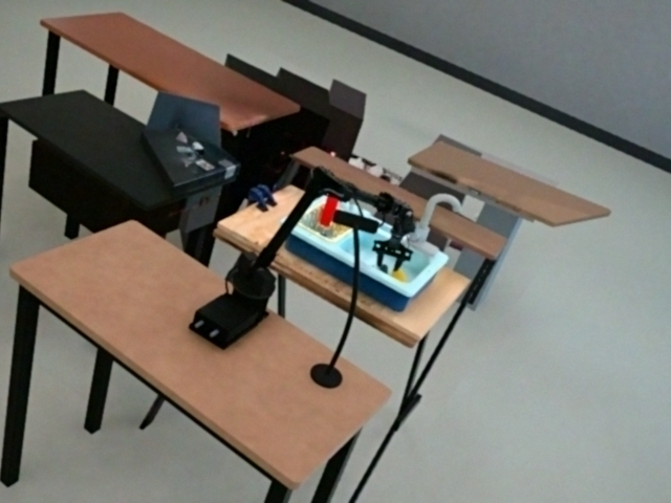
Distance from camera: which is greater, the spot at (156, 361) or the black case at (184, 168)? The black case at (184, 168)
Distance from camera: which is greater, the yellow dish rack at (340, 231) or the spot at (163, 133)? The spot at (163, 133)
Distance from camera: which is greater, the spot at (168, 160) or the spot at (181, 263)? The spot at (168, 160)
